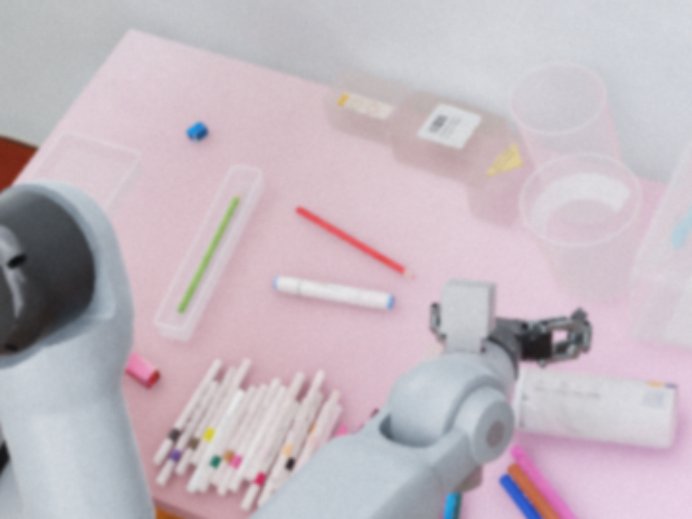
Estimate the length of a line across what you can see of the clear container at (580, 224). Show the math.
True size ≈ 12.9 cm
Endpoints: (580, 173), (580, 299)
Apparent size = 299 - 173 = 126 px
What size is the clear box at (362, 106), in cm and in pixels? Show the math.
True size ≈ 7.2 cm
Endpoints: (353, 138), (372, 75)
Apparent size = sqrt((372 - 353)^2 + (138 - 75)^2) = 66 px
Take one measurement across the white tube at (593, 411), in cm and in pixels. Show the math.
True size ≈ 6.2 cm
Endpoints: (591, 439), (598, 374)
Apparent size = sqrt((598 - 591)^2 + (439 - 374)^2) = 65 px
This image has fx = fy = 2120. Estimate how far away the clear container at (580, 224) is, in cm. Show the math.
Distance = focal length * true size / apparent size = 2120 * 12.9 / 126 = 217.0 cm
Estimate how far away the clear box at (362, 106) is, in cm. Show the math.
Distance = focal length * true size / apparent size = 2120 * 7.2 / 66 = 231.3 cm
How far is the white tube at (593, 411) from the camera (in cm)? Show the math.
Distance = focal length * true size / apparent size = 2120 * 6.2 / 65 = 202.2 cm
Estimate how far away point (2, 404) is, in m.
1.453
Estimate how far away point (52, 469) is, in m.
1.454
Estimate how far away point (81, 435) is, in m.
1.449
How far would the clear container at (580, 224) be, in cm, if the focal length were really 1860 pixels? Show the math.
Distance = focal length * true size / apparent size = 1860 * 12.9 / 126 = 190.4 cm
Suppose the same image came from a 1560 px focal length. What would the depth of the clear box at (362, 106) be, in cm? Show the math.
Distance = focal length * true size / apparent size = 1560 * 7.2 / 66 = 170.2 cm
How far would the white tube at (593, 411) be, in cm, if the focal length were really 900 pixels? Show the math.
Distance = focal length * true size / apparent size = 900 * 6.2 / 65 = 85.8 cm
